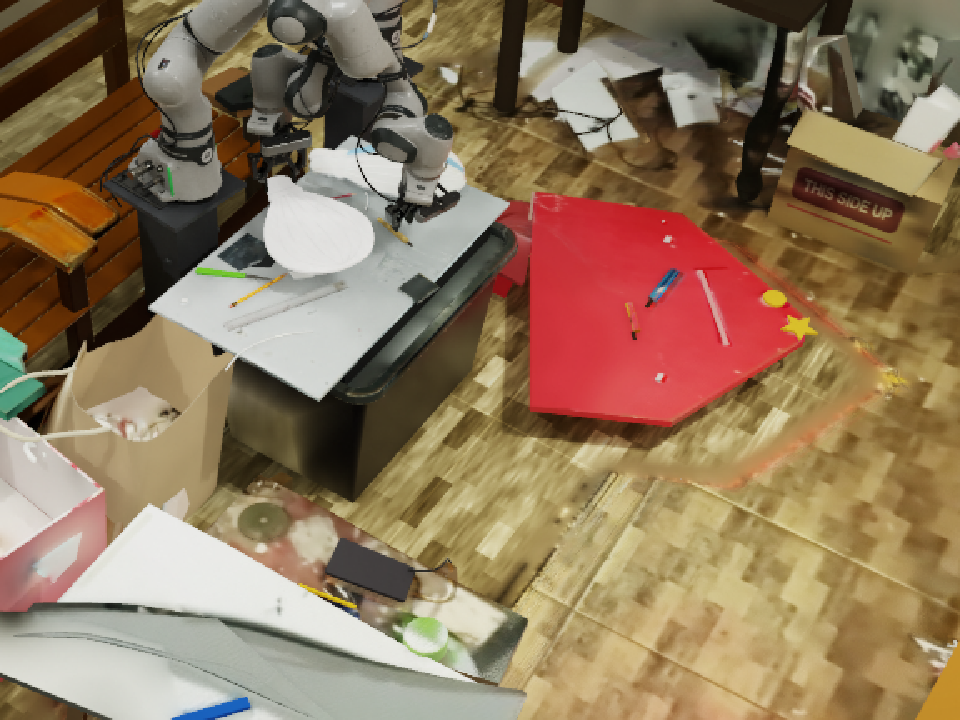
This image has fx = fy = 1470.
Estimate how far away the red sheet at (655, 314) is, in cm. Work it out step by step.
Actual span ≈ 66.9 cm
Edge pixels: (530, 301), (779, 328)
Span in pixels = √((779 − 530)² + (328 − 301)²) = 250 px
Distance from the camera = focal length × actual span / span in pixels = 1470 × 66.9 / 250 = 393.4 cm
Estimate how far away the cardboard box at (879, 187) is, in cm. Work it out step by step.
Actual span ≈ 45.7 cm
Edge pixels: (788, 153), (939, 210)
Span in pixels = √((939 − 788)² + (210 − 153)²) = 161 px
Distance from the camera = focal length × actual span / span in pixels = 1470 × 45.7 / 161 = 417.3 cm
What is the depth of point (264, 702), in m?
2.570
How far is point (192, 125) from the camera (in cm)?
324.9
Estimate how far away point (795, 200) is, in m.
4.408
